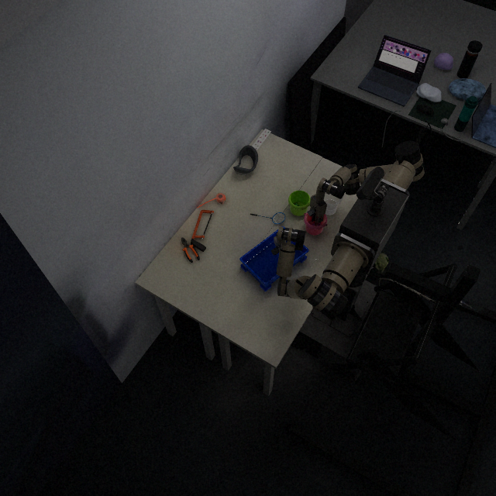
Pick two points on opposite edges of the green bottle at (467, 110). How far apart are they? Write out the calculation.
Real size ≈ 23.3 cm
Edges: (457, 131), (474, 96)
Apparent size = √((474 − 457)² + (131 − 96)²) = 39 px
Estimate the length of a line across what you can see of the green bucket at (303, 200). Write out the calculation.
Real size ≈ 13.6 cm
Edges: (299, 190), (299, 216)
Apparent size = 216 − 190 = 26 px
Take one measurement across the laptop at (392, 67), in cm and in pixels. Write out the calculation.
Real size ≈ 31.1 cm
Edges: (375, 61), (420, 79)
Apparent size = √((420 − 375)² + (79 − 61)²) = 48 px
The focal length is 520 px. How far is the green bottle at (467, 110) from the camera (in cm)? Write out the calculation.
Distance from the camera = focal length × real size / apparent size = 520 × 23.3 / 39 = 310.7 cm
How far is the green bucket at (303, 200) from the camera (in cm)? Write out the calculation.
Distance from the camera = focal length × real size / apparent size = 520 × 13.6 / 26 = 272.0 cm
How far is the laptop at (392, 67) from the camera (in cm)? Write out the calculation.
Distance from the camera = focal length × real size / apparent size = 520 × 31.1 / 48 = 336.9 cm
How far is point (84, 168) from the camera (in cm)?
186.4
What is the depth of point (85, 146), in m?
1.811
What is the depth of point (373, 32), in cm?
357.3
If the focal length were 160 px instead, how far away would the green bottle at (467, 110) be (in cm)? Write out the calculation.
Distance from the camera = focal length × real size / apparent size = 160 × 23.3 / 39 = 95.6 cm
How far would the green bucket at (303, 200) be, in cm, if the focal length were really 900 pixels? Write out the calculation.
Distance from the camera = focal length × real size / apparent size = 900 × 13.6 / 26 = 470.8 cm
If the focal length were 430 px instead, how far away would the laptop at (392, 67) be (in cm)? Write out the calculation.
Distance from the camera = focal length × real size / apparent size = 430 × 31.1 / 48 = 278.6 cm
